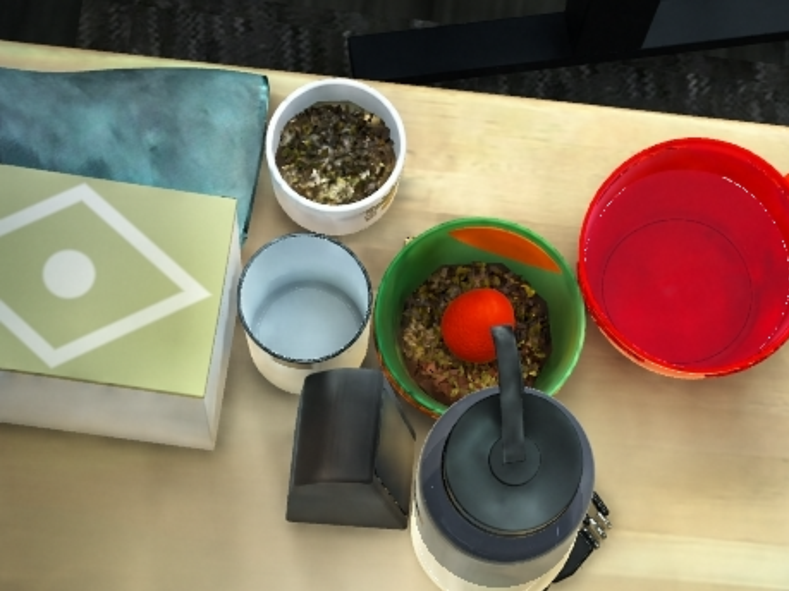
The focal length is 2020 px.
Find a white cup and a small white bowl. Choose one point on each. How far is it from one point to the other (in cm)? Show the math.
White cup: pixel (291, 329), depth ≈ 119.5 cm
Small white bowl: pixel (368, 210), depth ≈ 117.8 cm
Offset in the image plane ≈ 8.4 cm
Depth offset = 119.5 - 117.8 = 1.7 cm
Straight-line distance = √(offset in the image plane² + depth offset²) = √(8.4² + 1.7²) = 8.6 cm
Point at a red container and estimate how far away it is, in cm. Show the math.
Position in the image: (715, 220)
Edges: (685, 377), (708, 137)
Span in the image = √((708 - 685)² + (377 - 137)²) = 241 px
Actual span ≈ 14.4 cm
Depth = focal length · actual span / span in the image = 2020 · 14.4 / 241 = 120.7 cm
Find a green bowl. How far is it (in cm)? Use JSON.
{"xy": [566, 327], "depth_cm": 117.1}
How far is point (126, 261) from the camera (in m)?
1.041
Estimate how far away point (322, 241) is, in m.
1.120
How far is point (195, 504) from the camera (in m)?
1.167
